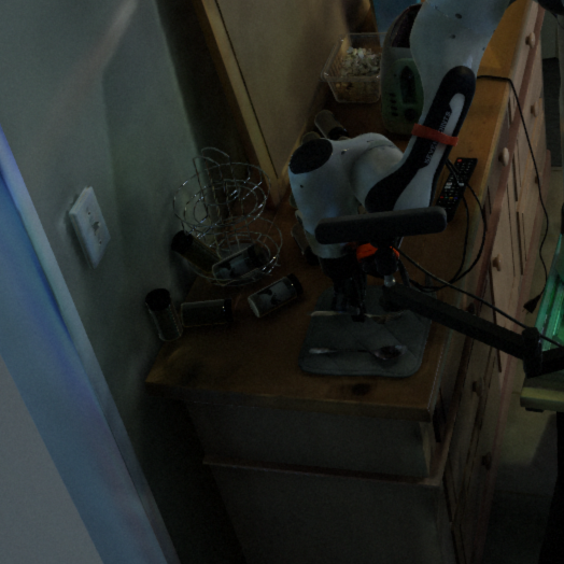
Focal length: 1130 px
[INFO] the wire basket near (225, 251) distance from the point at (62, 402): 0.5 m
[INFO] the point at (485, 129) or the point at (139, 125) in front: the point at (139, 125)
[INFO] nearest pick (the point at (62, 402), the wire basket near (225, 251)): the point at (62, 402)
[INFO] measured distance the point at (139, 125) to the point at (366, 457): 0.7 m
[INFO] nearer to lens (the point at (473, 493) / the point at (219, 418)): the point at (219, 418)
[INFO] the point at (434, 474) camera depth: 2.0 m
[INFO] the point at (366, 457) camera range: 2.0 m
